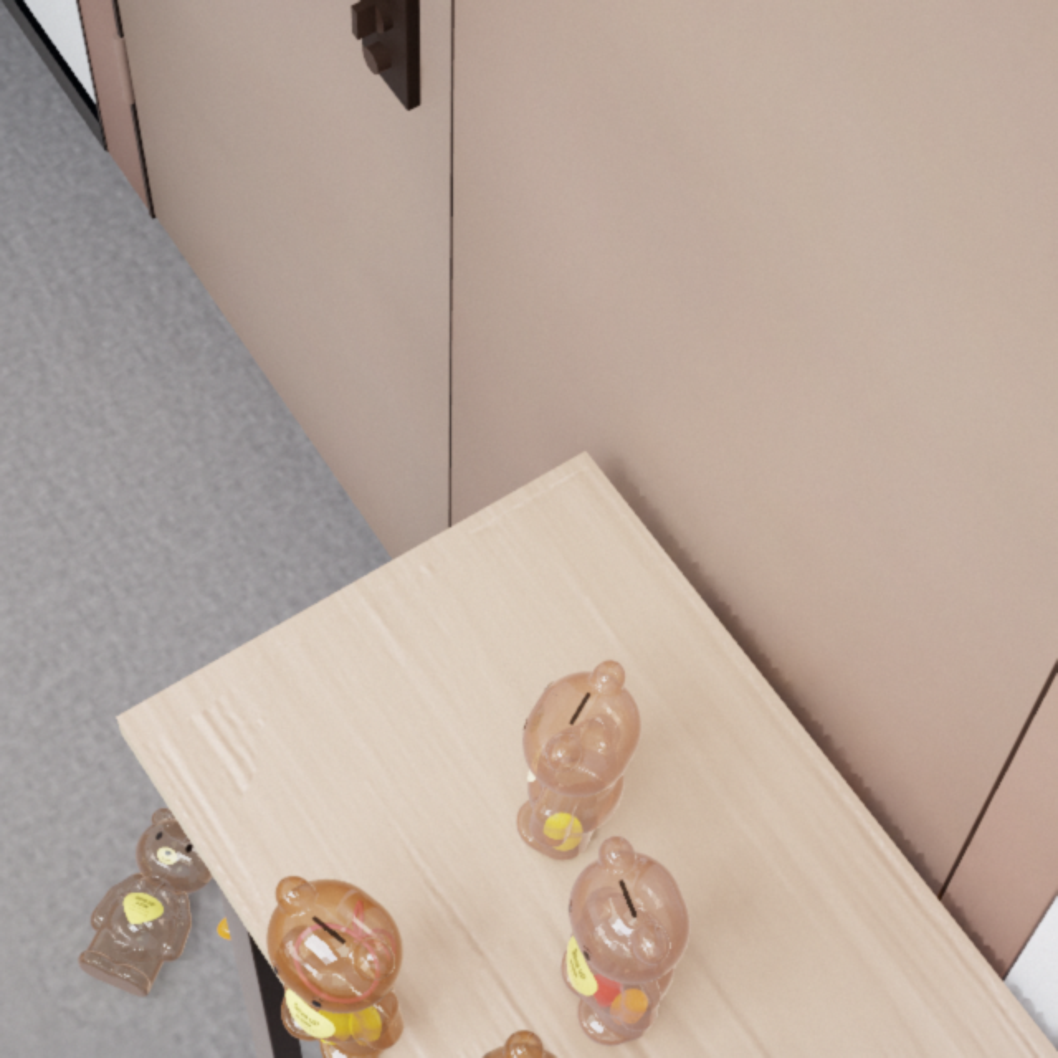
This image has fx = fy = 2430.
Prompt: teleop here, will the brown bear coin bank at 579,718 fit between the pads at 0.14 metres open?
Response: yes

Prompt: Guess how far the brown bear coin bank at 579,718 is from the lens. Report lengths in metres.
Response: 1.52 metres

Prompt: How far back from the lens is the brown bear bank at 141,926 (metres)?
Response: 2.33 metres

